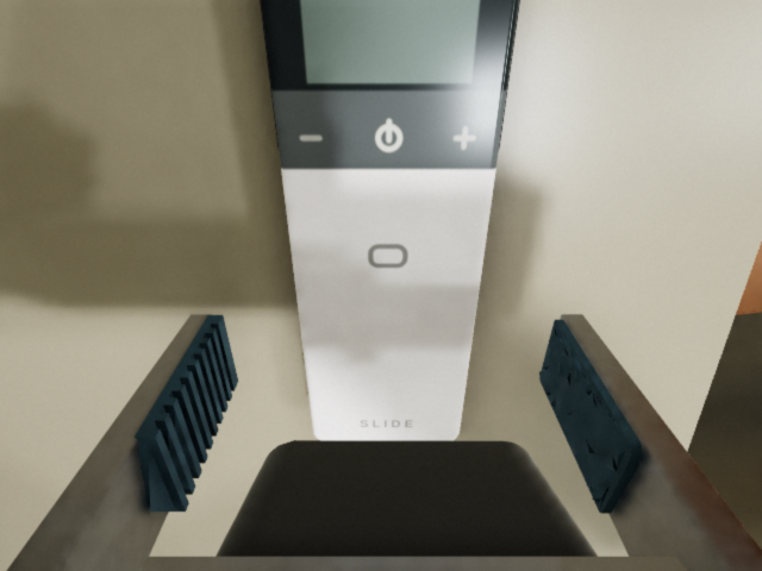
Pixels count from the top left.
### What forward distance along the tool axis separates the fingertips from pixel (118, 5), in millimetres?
About 35 mm

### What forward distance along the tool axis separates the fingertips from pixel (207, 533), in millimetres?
About 35 mm

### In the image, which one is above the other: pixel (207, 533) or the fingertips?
The fingertips

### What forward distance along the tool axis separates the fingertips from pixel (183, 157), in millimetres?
About 35 mm

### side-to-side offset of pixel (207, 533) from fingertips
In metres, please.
0.096 m to the left

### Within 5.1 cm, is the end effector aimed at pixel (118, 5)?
No

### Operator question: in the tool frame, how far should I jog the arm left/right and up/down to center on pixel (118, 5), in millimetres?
68 mm to the left / 83 mm up

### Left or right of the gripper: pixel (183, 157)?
Left

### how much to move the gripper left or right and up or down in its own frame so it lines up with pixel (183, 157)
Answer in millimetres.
60 mm to the left / 45 mm up

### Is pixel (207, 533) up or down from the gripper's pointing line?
Down

